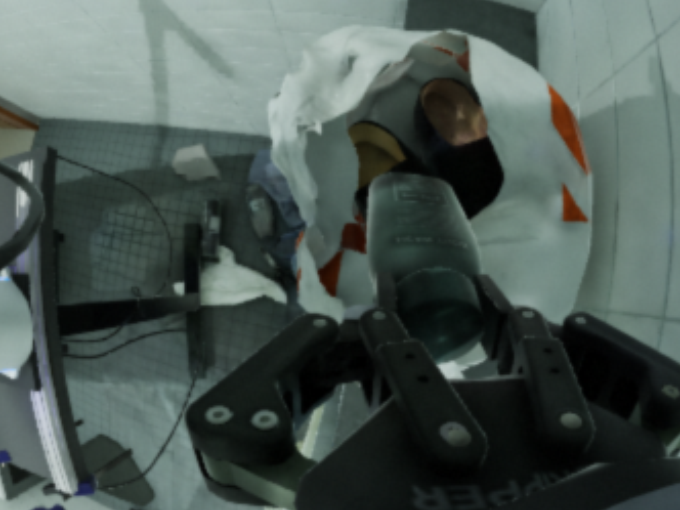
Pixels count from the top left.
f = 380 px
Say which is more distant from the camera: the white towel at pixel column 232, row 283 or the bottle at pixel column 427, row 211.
the white towel

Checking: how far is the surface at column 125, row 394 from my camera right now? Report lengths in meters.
1.415 meters

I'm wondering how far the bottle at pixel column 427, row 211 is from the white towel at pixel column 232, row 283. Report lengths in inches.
50.7 inches

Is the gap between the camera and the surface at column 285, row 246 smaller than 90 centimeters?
no

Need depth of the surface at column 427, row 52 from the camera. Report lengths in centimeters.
34.3 centimeters

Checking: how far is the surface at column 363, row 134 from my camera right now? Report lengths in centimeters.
40.5 centimeters

